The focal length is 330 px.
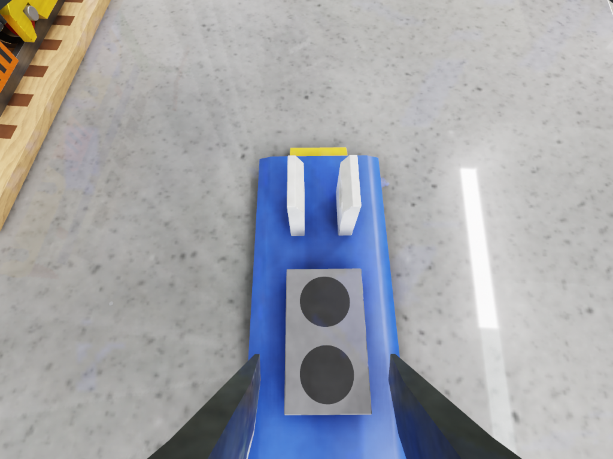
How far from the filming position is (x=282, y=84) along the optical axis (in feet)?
0.650

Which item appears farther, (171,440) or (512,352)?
(512,352)

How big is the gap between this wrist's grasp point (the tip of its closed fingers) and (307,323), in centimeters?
1.7

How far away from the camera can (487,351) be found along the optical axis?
140 mm

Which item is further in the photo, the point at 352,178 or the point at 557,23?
the point at 557,23

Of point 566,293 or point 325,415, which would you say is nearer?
point 325,415

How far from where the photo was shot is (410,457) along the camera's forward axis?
0.280 feet

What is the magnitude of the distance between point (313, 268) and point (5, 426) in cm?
13.9

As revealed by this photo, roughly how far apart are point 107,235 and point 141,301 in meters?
0.040

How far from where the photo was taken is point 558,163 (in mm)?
175

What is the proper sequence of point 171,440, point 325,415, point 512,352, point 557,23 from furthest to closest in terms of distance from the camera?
point 557,23
point 512,352
point 325,415
point 171,440

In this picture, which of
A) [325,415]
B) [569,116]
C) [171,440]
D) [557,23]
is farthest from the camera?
[557,23]

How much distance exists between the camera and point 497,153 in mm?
178

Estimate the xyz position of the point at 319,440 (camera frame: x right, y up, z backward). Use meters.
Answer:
(0.004, -0.074, -0.114)

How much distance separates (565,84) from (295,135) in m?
0.166

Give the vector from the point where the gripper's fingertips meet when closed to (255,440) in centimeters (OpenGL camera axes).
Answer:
(-2.4, -2.9, -1.2)

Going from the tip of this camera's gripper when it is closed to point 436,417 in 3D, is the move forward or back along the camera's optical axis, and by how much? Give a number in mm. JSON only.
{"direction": "back", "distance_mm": 30}

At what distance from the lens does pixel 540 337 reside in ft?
0.465

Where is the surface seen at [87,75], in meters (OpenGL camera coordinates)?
(-0.136, 0.096, -0.202)

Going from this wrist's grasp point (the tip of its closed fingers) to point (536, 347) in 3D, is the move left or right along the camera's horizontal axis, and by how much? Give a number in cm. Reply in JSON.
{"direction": "right", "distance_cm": 9.3}

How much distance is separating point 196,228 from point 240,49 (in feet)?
0.410

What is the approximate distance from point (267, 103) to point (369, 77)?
0.065 meters

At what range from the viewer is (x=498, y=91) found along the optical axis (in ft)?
0.638

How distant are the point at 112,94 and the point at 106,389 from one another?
163 mm

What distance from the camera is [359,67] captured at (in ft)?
0.665

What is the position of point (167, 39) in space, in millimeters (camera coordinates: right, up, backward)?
(-91, 124, -214)

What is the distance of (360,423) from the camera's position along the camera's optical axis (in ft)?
0.380
